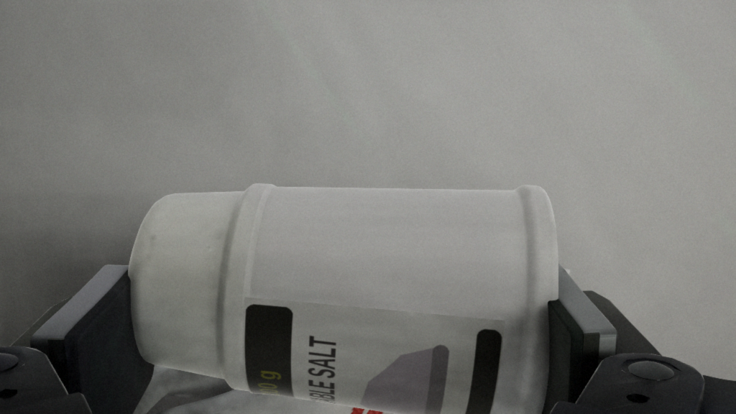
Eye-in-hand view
> Give the depth of the point at (10, 195) relative to the camera.
A: 378 millimetres
B: 238 millimetres
B: 238 millimetres
> Would the white container at pixel (206, 263) be farther from the viewpoint than the point at (249, 44)?
A: Yes
B: No
B: No
> depth of the point at (701, 162)
A: 589 millimetres
B: 123 millimetres
C: 56 millimetres
D: 269 millimetres
D: 269 millimetres
> Find the difference in distance from the camera, the point at (224, 175) versus the point at (101, 401).
A: 131 millimetres
B: 67 millimetres
A: 131 millimetres
> Tell me the distance between the point at (701, 162) and the white container at pixel (206, 263).
A: 201 millimetres
B: 627 millimetres
C: 355 millimetres
A: 201 millimetres
